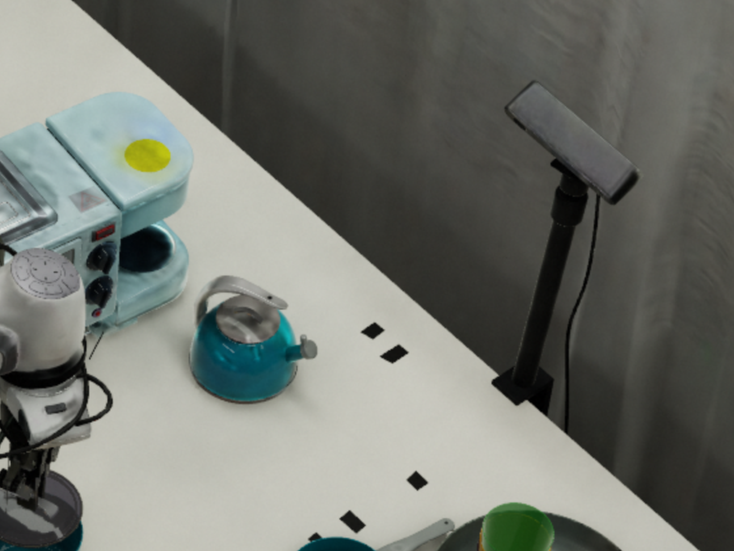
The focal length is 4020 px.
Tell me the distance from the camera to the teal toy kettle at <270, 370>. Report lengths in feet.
14.9ft.

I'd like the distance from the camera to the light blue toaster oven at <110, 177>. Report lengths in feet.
14.7ft.

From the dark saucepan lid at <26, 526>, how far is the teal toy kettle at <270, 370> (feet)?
1.4ft.

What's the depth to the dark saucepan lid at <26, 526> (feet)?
13.9ft.

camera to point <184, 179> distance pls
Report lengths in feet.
14.8ft.

